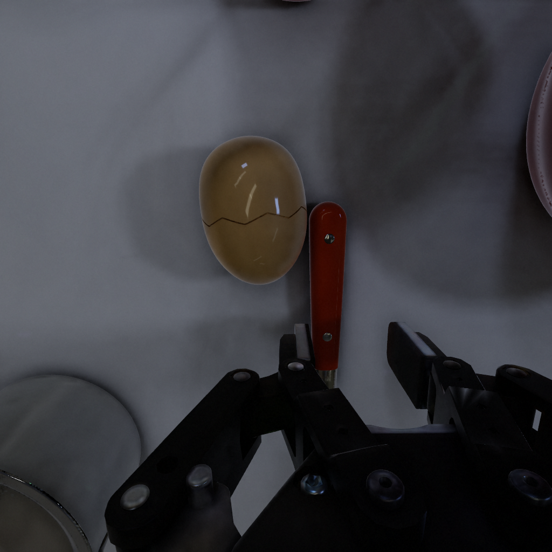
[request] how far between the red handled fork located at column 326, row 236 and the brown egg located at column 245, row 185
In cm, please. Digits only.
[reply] 5.2
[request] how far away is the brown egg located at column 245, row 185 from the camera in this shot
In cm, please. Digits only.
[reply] 12.3
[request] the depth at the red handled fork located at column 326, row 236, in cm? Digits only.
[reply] 15.9
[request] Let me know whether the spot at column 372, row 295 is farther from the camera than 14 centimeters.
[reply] Yes.
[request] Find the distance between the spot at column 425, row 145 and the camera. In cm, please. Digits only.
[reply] 16.3
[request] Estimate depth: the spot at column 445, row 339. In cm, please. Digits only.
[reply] 18.9
